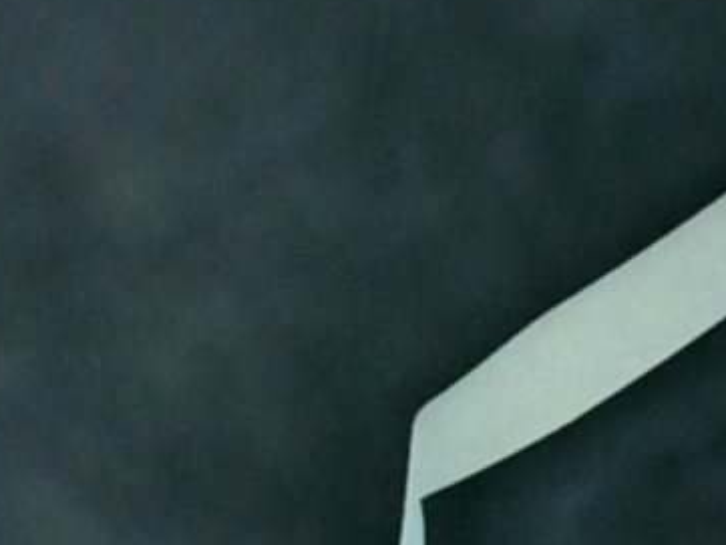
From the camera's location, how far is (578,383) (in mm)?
157

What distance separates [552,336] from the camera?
166 mm

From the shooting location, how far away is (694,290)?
0.155 m

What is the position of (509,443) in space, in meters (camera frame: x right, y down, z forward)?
(0.014, 0.016, 0.157)

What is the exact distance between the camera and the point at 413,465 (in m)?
0.165

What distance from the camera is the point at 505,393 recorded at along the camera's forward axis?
164mm

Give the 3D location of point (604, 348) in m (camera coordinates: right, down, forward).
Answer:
(0.022, 0.007, 0.159)

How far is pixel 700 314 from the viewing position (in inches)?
5.98

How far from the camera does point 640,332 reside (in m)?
0.157

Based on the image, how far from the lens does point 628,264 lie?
0.167 meters

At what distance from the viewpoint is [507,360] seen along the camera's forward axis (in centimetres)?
16.9
